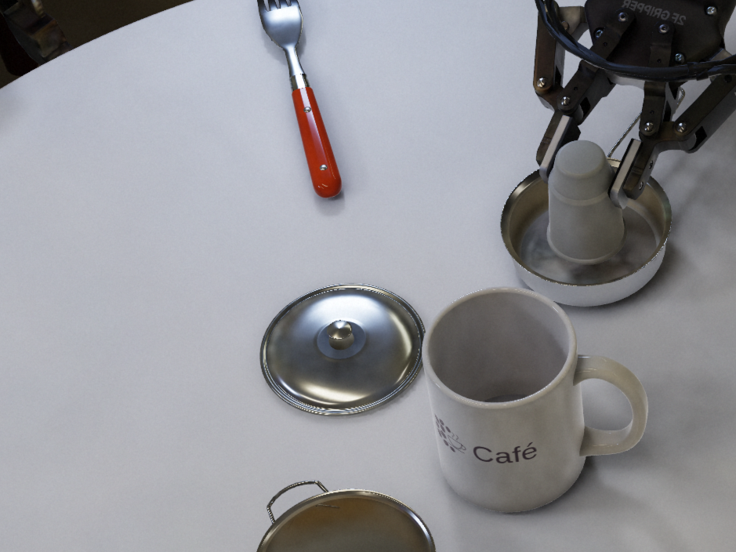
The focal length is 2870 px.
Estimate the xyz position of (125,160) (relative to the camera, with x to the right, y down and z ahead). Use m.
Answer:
(-0.149, -0.071, 1.768)

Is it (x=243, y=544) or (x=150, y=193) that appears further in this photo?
(x=150, y=193)

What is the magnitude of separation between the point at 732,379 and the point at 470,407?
0.187 meters

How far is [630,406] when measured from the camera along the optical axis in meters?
1.603

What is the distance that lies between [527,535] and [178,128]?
1.254 feet

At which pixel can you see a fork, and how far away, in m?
[317, 137], 1.745 m

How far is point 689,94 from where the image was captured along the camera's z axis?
1748 millimetres

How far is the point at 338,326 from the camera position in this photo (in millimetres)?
1637

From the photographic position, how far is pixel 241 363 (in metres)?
1.655

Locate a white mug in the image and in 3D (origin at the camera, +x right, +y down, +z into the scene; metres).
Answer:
(513, 411), at (0.076, 0.070, 1.494)

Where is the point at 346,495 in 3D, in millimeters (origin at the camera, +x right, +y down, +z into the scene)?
(-11, 115, 1504)

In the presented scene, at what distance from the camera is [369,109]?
1.771 metres

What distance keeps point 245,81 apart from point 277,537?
397 mm

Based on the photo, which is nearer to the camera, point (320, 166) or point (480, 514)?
point (480, 514)

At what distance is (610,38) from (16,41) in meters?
0.482

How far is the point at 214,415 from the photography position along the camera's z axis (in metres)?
1.633

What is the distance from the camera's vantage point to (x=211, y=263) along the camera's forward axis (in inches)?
67.19

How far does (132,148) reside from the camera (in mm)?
1774
